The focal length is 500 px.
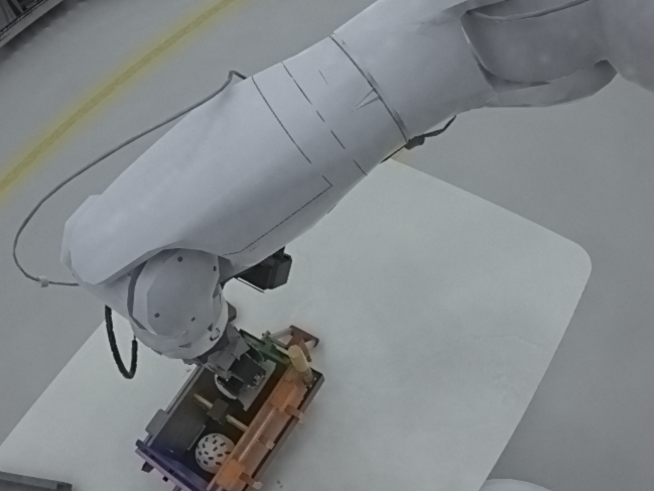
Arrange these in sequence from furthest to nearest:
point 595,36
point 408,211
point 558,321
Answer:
point 408,211 → point 558,321 → point 595,36

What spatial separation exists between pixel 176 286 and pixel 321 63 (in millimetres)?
158

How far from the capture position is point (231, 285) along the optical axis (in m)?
0.736

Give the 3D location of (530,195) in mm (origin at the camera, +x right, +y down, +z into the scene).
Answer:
(680, -170, 1559)

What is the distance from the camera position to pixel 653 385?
1.144 meters

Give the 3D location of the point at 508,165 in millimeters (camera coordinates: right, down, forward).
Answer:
(633, -279, 1640)

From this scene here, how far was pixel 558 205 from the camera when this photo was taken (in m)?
1.521

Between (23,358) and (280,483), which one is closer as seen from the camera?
(280,483)

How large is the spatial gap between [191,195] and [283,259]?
0.235m

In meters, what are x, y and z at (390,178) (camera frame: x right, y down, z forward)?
(0.105, -0.109, 0.809)

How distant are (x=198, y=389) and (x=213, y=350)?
0.522ft

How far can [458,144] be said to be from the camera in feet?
5.659

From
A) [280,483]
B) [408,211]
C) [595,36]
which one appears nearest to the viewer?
[595,36]

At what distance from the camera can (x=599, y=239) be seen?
4.682ft

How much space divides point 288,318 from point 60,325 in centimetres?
121.7

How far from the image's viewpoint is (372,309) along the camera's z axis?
68.2cm

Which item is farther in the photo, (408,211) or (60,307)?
(60,307)

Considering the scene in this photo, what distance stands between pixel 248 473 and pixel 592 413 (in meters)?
1.016

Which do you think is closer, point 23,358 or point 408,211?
point 408,211

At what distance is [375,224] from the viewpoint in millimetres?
762

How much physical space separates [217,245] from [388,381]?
0.407 m

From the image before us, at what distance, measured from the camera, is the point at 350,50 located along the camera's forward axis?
0.852ft

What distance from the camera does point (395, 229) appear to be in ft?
2.465
